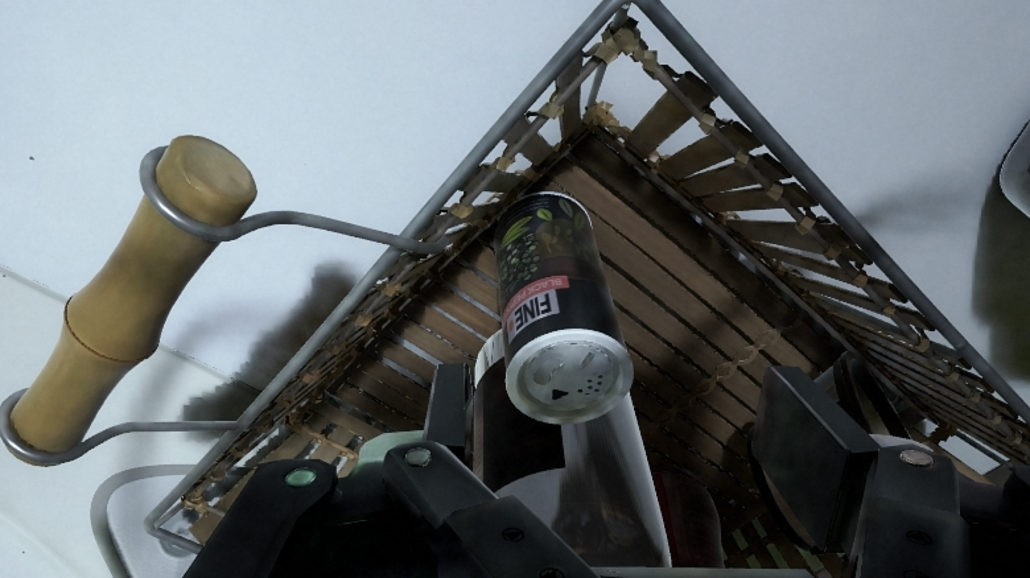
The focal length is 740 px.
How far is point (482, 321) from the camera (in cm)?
33.4
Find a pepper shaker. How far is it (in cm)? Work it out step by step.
Position in the image: (536, 239)
Edges: (501, 324), (610, 292)
Size in the image = sqrt((610 - 501)^2 + (324 - 292)^2) = 114 px
True size ≈ 3.9 cm
Depth = focal length * true size / size in the image = 740 * 3.9 / 114 = 25.3 cm
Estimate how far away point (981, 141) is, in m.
0.297
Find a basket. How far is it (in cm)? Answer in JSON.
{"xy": [209, 181], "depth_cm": 14.7}
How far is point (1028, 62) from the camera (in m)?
0.277
